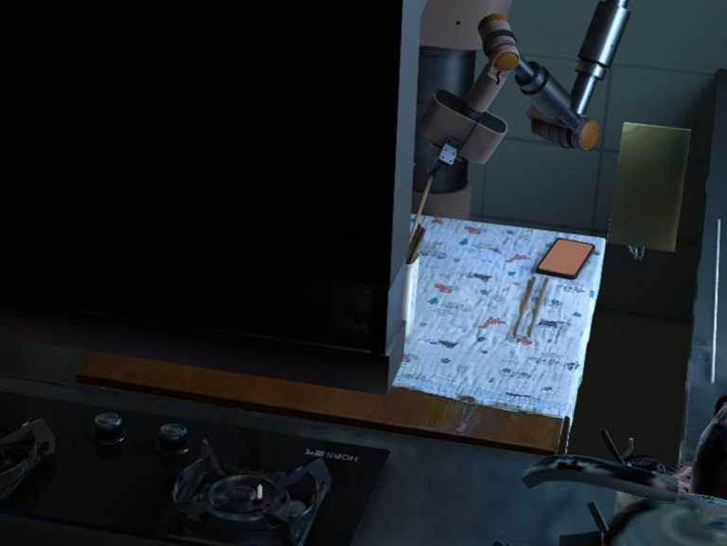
- closer to camera (the smartphone located at [575, 256] vs the spot at [84, 463]): the spot at [84, 463]
- more distant: the spot at [493, 82] or the spot at [339, 507]: the spot at [493, 82]
- the spot at [594, 120]–the smartphone located at [575, 256] distance: 0.3 m
- which farther the spot at [505, 9] vs the spot at [117, 412]: the spot at [505, 9]
- the spot at [594, 120] range from camera: 2.9 m
- real distance the spot at [84, 463] to the spot at [589, 252]: 1.2 m
- distance from camera to the spot at [589, 252]: 2.9 m
